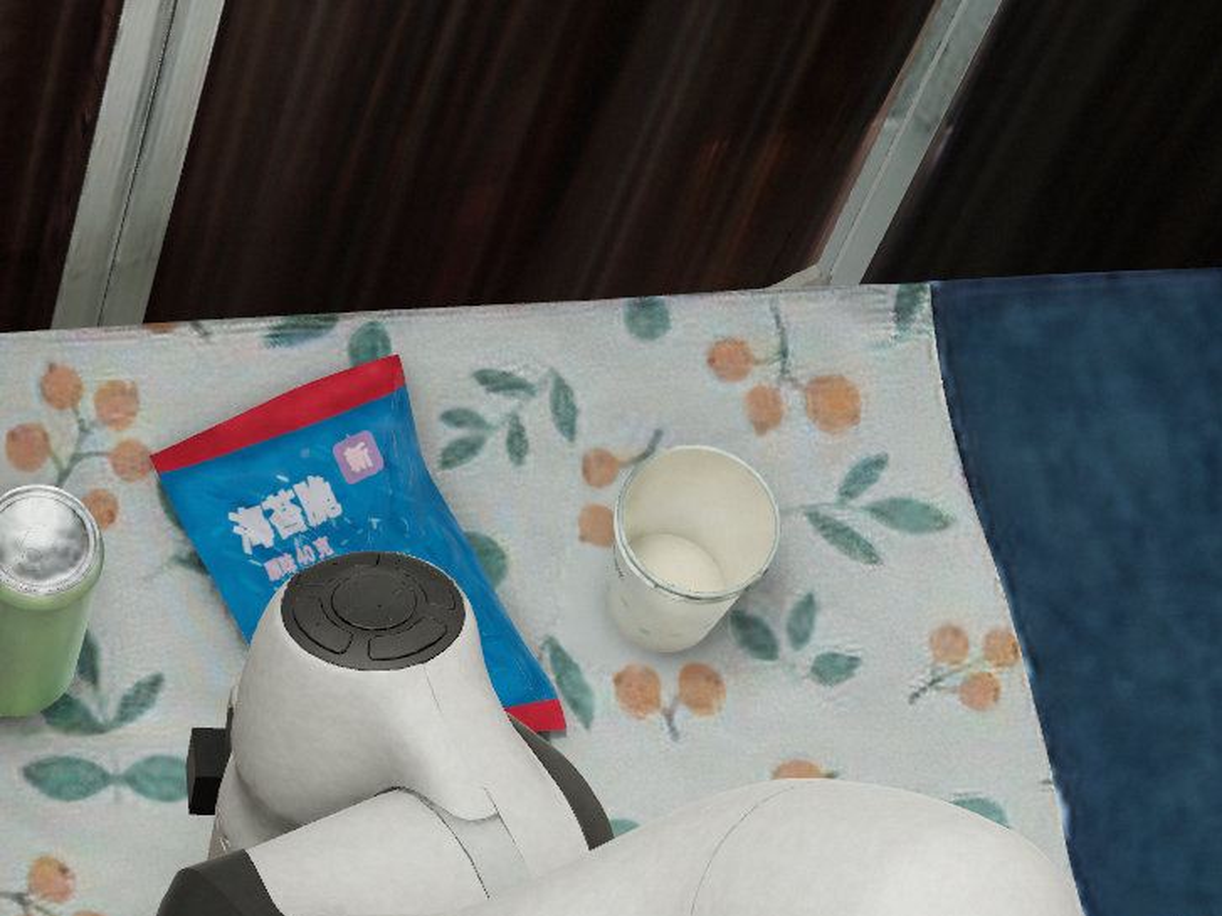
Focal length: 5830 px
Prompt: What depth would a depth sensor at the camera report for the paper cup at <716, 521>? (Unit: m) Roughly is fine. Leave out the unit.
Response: 2.6

